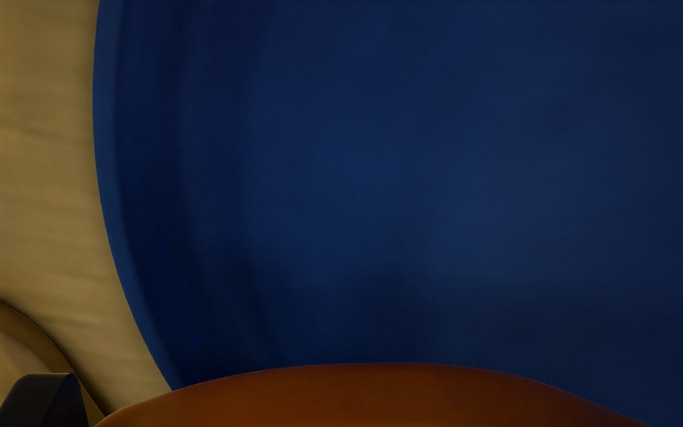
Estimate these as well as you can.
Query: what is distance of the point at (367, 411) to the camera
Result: Roughly 9.0 centimetres from the viewpoint.
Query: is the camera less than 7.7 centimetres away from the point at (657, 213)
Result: No.
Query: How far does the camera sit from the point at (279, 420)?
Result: 8.8 centimetres.
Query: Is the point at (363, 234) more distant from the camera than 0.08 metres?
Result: Yes.
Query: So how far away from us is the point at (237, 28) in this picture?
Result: I'd say 10.9 centimetres.
